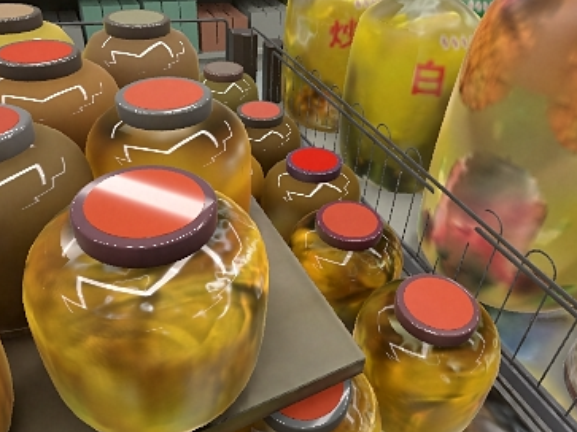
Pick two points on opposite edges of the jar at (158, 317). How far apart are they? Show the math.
Real span: about 11.5 cm
Edge pixels: (31, 330), (266, 307)
Span in pixels = sqrt((266 - 31)^2 + (330 - 307)^2) = 236 px
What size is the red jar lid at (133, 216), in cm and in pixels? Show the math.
Real span: about 7.2 cm
Edge pixels: (68, 216), (217, 216)
Span in pixels = 217 - 68 = 149 px
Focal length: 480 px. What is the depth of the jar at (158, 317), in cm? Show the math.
Distance = focal length * real span / span in pixels = 480 * 11.5 / 236 = 23.4 cm
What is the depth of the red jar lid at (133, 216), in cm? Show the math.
Distance = focal length * real span / span in pixels = 480 * 7.2 / 149 = 23.2 cm
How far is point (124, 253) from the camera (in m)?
0.224
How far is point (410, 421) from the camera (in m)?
0.410
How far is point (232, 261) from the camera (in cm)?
25.1
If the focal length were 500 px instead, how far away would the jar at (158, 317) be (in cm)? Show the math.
Distance = focal length * real span / span in pixels = 500 * 11.5 / 236 = 24.4 cm
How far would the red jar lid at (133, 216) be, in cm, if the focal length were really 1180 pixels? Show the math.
Distance = focal length * real span / span in pixels = 1180 * 7.2 / 149 = 57.0 cm
